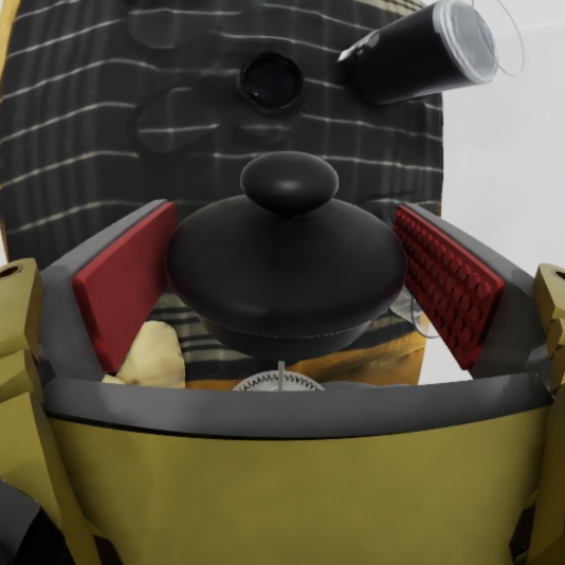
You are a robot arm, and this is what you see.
[INFO] the cylindrical container relative to gripper: right by 4.6 inches, then up by 4.4 inches, then forward by 4.2 inches
[INFO] the black round cap relative to gripper: left by 0.4 inches, then up by 3.5 inches, then forward by 8.0 inches
